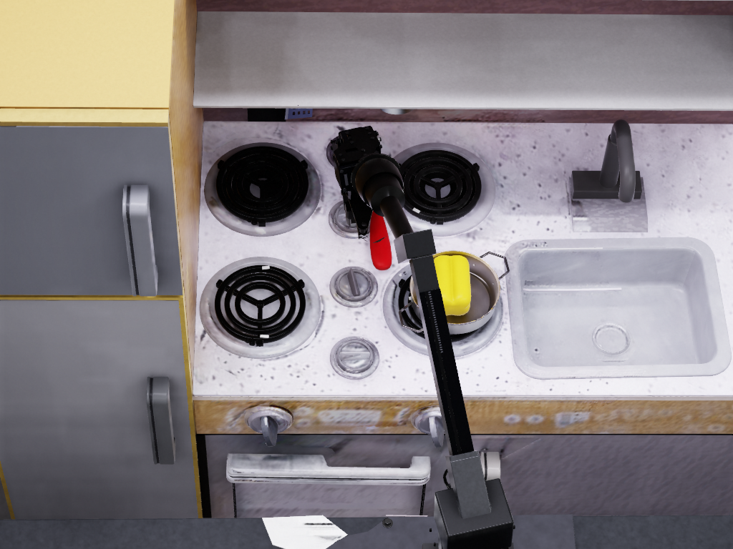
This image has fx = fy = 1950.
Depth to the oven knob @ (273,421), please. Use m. approx. 2.17 metres
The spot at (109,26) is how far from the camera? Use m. approx. 1.79 metres
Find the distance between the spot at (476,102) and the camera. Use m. approx. 2.12 metres
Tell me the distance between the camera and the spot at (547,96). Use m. approx. 2.13 metres
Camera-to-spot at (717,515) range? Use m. approx. 2.07 metres
